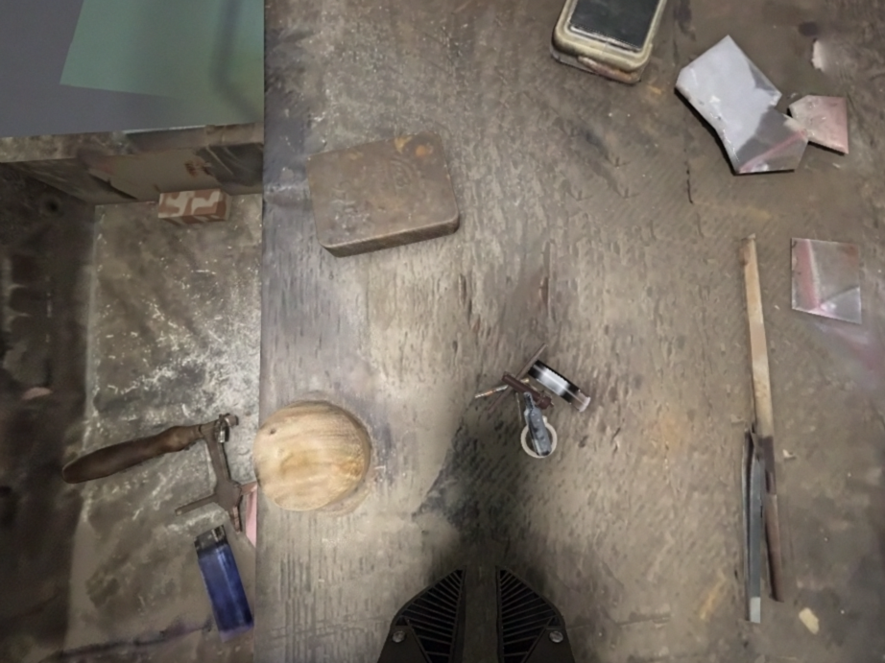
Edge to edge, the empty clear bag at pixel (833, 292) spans 4 cm.
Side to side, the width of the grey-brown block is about 8 cm.
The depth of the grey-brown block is 22 cm.
